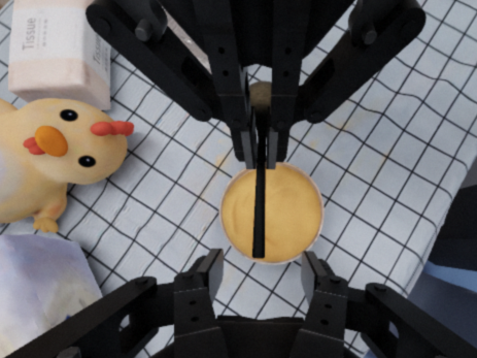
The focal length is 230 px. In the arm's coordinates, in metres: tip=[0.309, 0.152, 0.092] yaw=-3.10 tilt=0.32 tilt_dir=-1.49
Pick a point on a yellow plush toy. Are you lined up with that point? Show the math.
Yellow plush toy: pixel (18, 175)
Going straight down, the gripper lands at: (264, 254)
Offset right in the image ≈ -0.247 m
Offset up in the image ≈ 0.072 m
Image right, in the arm's axes = (cos(yaw), sin(yaw)) = (cos(-3.10), sin(-3.10)) = (-0.999, -0.042)
Image up, in the arm's axes = (-sin(yaw), cos(yaw)) = (0.042, -0.999)
Move = offset right · image right + offset up · image up = -0.247 · (-0.999, -0.042) + 0.072 · (0.042, -0.999) = (0.250, -0.062) m
New position = tip + move = (0.309, 0.152) + (0.250, -0.062) = (0.559, 0.090) m
Length of the move = √(0.250² + (-0.062)²) = 0.258 m
Lined up (within 0.02 m)? 0.258 ≥ 0.02, so no
